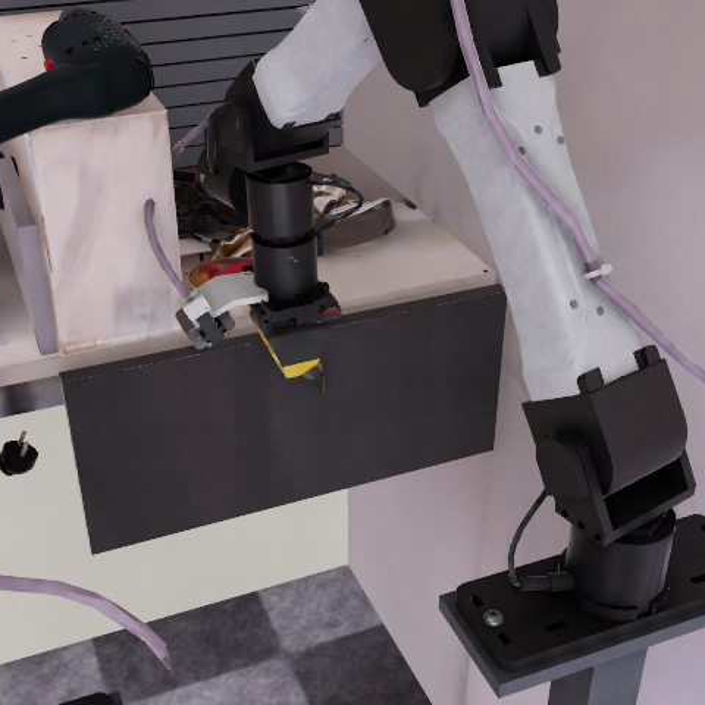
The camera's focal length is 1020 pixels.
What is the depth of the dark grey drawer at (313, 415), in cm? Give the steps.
Actual size ≈ 45.0 cm
Edges: (75, 463), (499, 378)
Size in the image = √((499 − 75)² + (463 − 378)²) = 432 px
Distance from the camera = focal length × actual size ÷ size in the image = 1020 × 45.0 ÷ 432 = 106.2 cm
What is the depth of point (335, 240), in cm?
109.9
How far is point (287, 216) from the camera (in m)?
0.850
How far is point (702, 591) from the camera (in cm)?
65.4
